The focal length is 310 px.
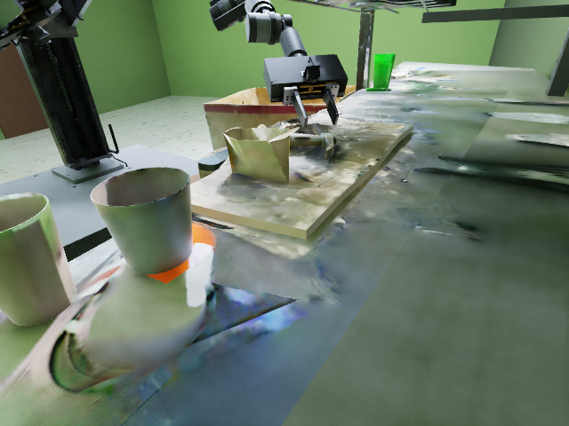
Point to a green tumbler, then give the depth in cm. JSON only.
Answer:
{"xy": [387, 61], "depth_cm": 105.4}

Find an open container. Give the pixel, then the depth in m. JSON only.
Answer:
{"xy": [272, 144], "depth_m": 0.411}

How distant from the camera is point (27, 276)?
22.4cm

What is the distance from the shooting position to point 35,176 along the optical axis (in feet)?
3.559

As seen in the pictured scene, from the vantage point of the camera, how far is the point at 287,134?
0.421 metres

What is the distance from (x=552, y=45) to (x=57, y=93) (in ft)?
6.748

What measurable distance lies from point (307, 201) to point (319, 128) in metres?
0.265

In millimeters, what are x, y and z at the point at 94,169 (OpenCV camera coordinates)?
(-653, -151, 1077)

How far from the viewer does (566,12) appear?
0.878m

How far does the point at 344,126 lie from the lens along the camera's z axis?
0.686 metres

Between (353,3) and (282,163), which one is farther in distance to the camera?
(353,3)

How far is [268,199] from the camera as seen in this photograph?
394mm

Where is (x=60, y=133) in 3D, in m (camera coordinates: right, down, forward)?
(-0.689, -0.244, 0.961)

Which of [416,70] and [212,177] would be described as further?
[416,70]

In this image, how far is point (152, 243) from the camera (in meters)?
0.273

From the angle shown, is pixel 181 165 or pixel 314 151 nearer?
pixel 314 151

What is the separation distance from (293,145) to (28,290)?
0.415m

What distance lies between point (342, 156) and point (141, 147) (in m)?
1.078

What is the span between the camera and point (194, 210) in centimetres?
38.8

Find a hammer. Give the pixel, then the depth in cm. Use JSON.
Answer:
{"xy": [310, 139], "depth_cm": 54.3}
